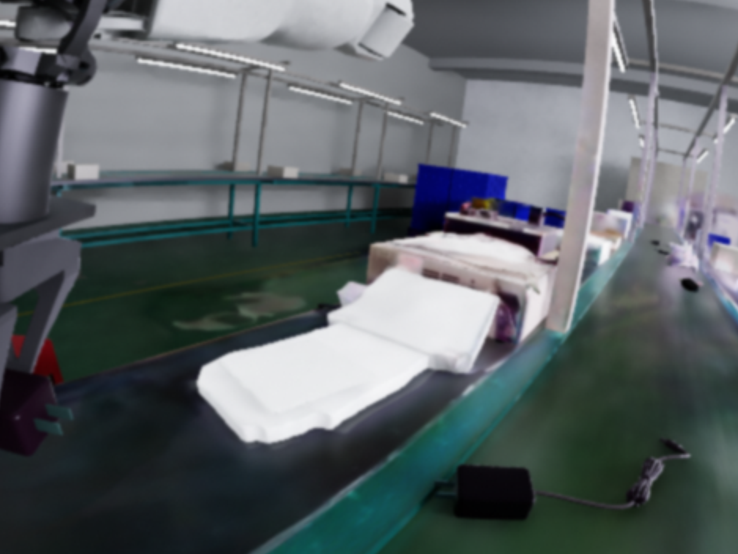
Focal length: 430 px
I'd like to know which is nearer the camera: the surface at column 667, row 323 or the surface at column 603, row 537. -> The surface at column 603, row 537.
Does the black power adapter at column 474, row 494 fall at a range of less than 10 centimetres from the camera? -> No.
Tell me how far it is between the surface at column 677, row 499 and the black power adapter at column 474, row 494. -> Roughly 20.4 centimetres.
Find out if the surface at column 546, row 392 is farther than 94 centimetres from the camera -> No.
